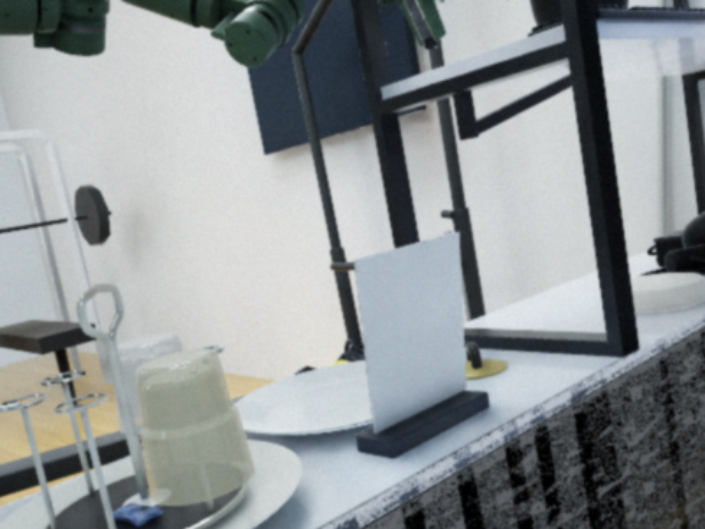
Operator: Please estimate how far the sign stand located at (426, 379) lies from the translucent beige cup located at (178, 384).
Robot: 0.30 meters.
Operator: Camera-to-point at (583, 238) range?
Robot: 2.13 meters.
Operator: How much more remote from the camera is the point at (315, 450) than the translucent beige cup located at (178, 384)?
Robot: 0.21 meters.
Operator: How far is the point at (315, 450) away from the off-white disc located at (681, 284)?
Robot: 0.64 meters.
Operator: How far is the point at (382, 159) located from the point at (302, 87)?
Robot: 1.58 meters.
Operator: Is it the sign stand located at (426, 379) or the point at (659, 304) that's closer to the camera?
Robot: The sign stand located at (426, 379).
